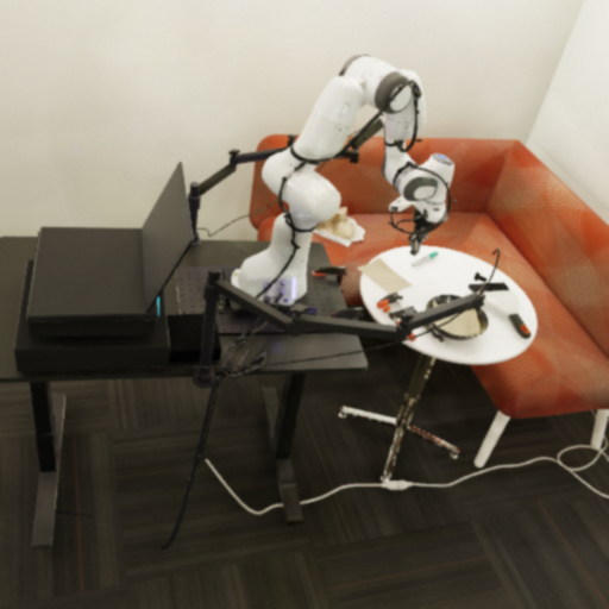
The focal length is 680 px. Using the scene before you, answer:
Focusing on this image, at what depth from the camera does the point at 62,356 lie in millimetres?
1635

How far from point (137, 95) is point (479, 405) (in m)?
1.965

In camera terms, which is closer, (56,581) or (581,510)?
(56,581)

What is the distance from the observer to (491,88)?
3.274 metres

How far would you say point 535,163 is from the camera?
3.096 meters

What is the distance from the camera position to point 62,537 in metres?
2.178

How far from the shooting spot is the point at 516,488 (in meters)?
2.651

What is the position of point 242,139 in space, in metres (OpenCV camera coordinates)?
(-0.283, -0.746, 3.069)

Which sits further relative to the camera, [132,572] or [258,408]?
[258,408]

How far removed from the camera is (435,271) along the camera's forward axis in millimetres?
2403

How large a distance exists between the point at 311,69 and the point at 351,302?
103.6 centimetres

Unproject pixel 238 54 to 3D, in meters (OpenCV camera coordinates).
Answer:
(-0.274, -1.038, 2.810)

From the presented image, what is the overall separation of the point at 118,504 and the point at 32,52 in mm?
1709

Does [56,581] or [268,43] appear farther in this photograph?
[268,43]

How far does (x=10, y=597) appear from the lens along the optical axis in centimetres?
200.5

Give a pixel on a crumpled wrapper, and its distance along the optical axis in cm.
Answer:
(346, 242), 293.9 cm

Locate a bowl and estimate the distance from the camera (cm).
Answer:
(483,326), 212.8 cm

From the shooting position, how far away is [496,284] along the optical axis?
7.773 feet

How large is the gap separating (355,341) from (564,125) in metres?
2.001

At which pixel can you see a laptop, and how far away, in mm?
(70,275), 1699 mm
